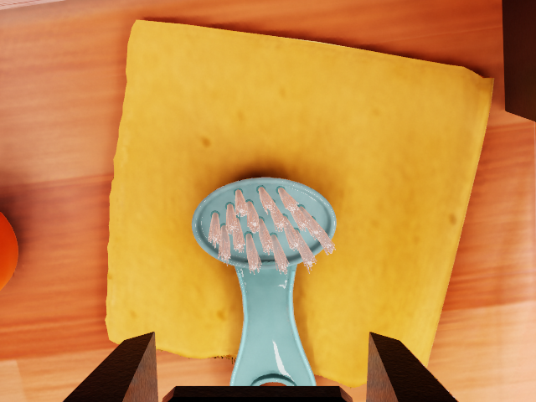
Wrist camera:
- Tell me the sideways distance I'd have to cover to line up with the point at [383, 244]. I need it in centimetres. Round it. Say it as you would aloud.
- Four centimetres right
- The teal brush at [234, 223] — how much sideways and how much up or down to line up in centimetres? Round it. Say it as you would aloud.
- One centimetre left / four centimetres up
- lateral offset of the point at [517, 29] from the gripper fingers in centimetres? Round it. Say it as you would aloud.
- Seven centimetres right
- How far must the end effector move forward until its tips are level with the point at [397, 195] in centimetres? Round it. Say it as you would aloud.
- Four centimetres
- Along the approach direction, how far is the point at [383, 244] past the fingertips in centimetres? Round it. Say it as you would aloud.
- Four centimetres
- Left or right of the claw is the point at [397, 195]?
- Right
